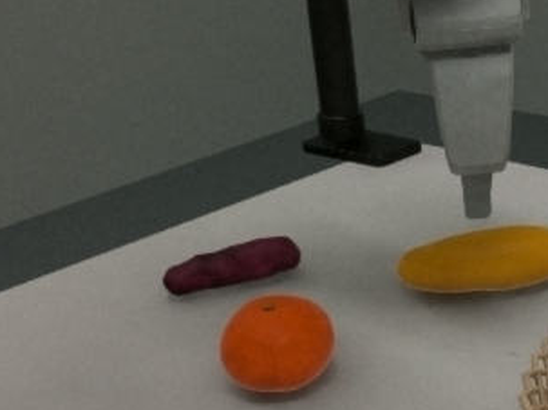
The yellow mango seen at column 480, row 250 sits 27 in from the camera.
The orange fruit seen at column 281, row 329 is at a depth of 24 in.
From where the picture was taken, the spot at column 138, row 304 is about 31 in away.
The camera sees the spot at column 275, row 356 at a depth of 24 in.
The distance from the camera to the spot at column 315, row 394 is 24 in.
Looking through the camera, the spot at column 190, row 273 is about 31 in away.
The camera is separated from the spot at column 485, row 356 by 25 in.
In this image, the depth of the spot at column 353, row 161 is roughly 41 in.
